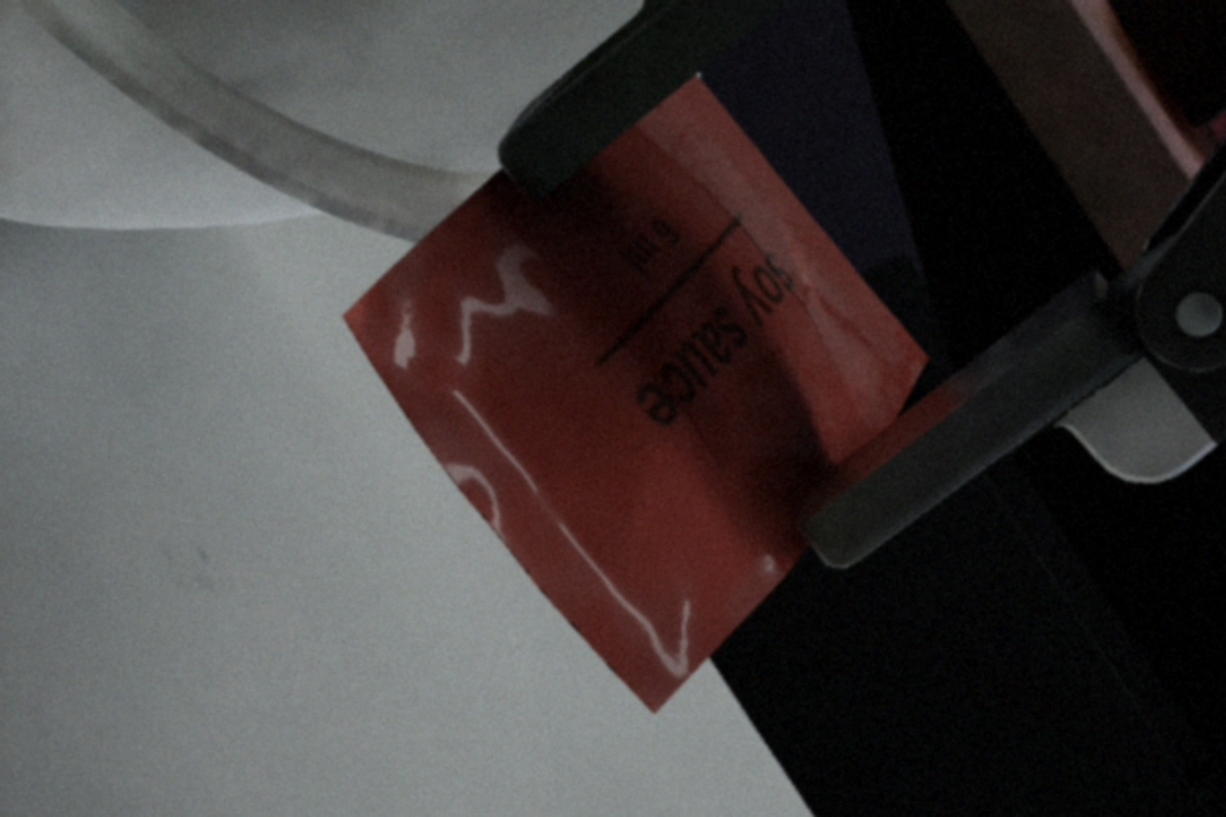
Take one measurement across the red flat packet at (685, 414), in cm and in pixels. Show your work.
Actual size ≈ 4.9 cm
Edges: (491, 176), (801, 555)
Size in pixels = √((801 − 491)² + (555 − 176)²) = 490 px
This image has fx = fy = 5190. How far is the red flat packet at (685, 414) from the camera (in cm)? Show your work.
Depth = focal length × actual size ÷ size in pixels = 5190 × 4.9 ÷ 490 = 51.9 cm
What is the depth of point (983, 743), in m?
2.048
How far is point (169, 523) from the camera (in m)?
0.606
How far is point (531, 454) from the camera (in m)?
0.495
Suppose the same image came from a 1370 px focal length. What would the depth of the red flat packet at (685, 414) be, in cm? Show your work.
Depth = focal length × actual size ÷ size in pixels = 1370 × 4.9 ÷ 490 = 13.7 cm
